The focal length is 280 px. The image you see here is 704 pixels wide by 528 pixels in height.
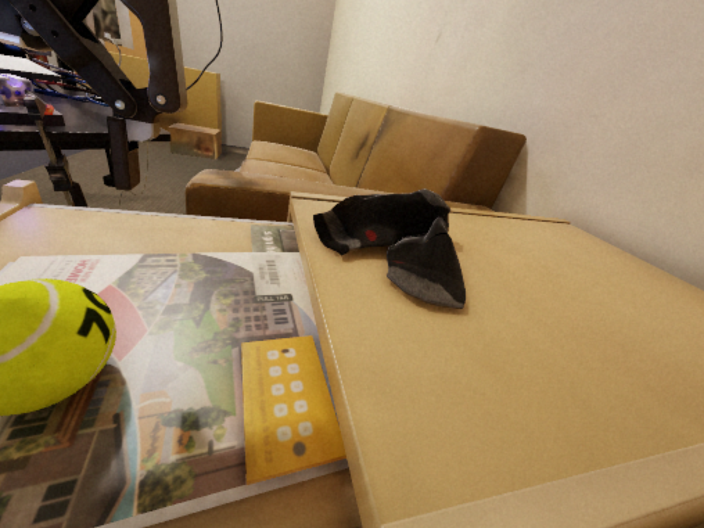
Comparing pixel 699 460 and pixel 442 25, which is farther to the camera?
pixel 442 25

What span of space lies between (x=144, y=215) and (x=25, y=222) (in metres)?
0.11

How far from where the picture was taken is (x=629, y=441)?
0.18m

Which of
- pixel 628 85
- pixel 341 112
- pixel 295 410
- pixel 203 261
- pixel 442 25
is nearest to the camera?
pixel 295 410

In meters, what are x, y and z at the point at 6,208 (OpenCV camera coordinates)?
(-0.378, -0.062, 0.273)

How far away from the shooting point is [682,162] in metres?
0.45

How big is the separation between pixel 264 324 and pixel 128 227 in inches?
8.82

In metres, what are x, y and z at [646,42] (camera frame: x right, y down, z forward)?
(0.478, -0.368, 0.484)

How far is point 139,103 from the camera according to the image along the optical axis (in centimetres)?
13.0

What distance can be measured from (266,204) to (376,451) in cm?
45.3

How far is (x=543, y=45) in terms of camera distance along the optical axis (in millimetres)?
651

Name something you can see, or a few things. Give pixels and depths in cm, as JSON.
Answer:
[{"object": "yellow card", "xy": [305, 423], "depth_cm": 16.8}, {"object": "yellow green tennis ball", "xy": [45, 362], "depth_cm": 11.9}, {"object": "black sock", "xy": [361, 219], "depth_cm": 32.5}]

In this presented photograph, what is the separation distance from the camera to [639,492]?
15.3 cm

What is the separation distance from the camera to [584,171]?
56.8 cm

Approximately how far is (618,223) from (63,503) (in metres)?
0.72

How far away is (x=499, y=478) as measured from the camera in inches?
5.71

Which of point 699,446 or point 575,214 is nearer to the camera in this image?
point 699,446

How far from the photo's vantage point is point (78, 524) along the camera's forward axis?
11.5cm
